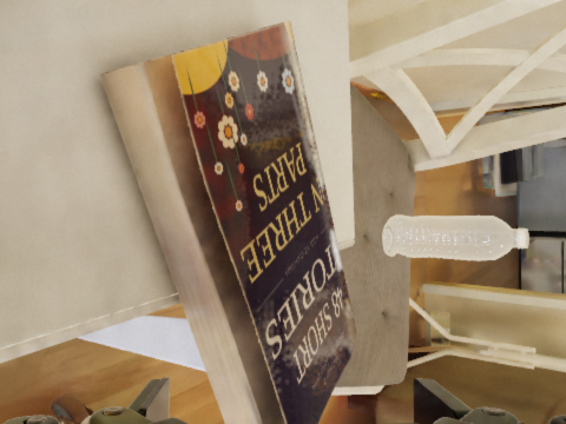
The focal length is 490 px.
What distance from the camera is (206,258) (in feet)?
0.659

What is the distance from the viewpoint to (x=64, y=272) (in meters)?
0.177

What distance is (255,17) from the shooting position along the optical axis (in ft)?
0.871

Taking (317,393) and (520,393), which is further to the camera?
(520,393)

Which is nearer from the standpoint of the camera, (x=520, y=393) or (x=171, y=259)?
(x=171, y=259)

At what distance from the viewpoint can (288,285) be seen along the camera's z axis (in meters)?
0.229

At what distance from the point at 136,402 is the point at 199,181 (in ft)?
0.287

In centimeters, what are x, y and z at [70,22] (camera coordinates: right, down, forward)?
(-7.8, -7.0, 17.7)

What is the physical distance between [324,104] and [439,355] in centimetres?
157.5

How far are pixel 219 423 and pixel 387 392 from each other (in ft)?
2.363

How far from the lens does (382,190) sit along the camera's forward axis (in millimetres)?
764

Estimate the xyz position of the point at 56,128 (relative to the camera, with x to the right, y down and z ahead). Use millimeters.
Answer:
(-82, -30, 173)

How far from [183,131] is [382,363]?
2.163ft

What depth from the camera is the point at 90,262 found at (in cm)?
18.6

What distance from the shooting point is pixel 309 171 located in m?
0.251

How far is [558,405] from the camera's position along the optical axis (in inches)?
60.70

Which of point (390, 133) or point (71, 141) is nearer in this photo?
point (71, 141)
